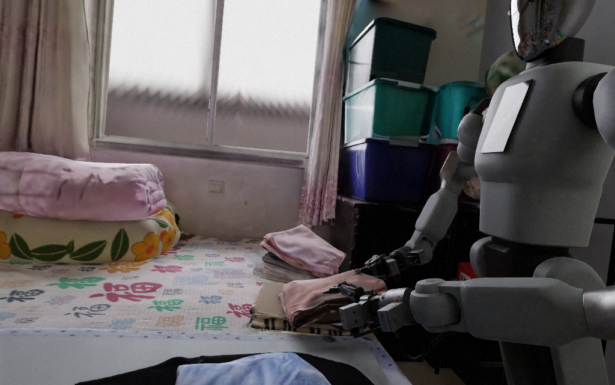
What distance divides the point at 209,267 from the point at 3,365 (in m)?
0.82

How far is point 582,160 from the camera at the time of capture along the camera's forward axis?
686 mm

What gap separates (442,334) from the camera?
2.268ft

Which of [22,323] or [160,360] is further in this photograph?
[22,323]

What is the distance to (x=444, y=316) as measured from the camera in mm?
668

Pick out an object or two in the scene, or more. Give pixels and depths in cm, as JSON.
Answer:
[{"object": "white dotted cloth", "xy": [385, 360], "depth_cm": 87.0}, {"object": "floral folded quilt", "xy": [51, 233], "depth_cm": 144.5}, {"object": "green storage box", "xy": [387, 104], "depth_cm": 164.3}, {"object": "pink folded quilt", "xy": [48, 186], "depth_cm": 146.5}, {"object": "dark blue storage box", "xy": [402, 183], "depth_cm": 170.5}]

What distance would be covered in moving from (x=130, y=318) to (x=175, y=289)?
0.25 meters

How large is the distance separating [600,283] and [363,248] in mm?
1027

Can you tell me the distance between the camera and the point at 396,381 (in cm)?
78.1

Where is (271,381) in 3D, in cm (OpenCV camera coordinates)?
(-6.7, 34.8, 65.9)

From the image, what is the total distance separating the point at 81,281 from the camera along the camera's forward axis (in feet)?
4.08

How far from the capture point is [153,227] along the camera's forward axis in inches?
61.30

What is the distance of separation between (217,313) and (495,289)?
0.77 m

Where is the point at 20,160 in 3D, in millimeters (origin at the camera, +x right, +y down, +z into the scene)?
(-1195, -134, 1487)

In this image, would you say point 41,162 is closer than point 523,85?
No

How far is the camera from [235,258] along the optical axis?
1.72 metres

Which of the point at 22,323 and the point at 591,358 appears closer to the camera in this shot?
the point at 591,358

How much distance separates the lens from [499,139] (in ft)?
2.51
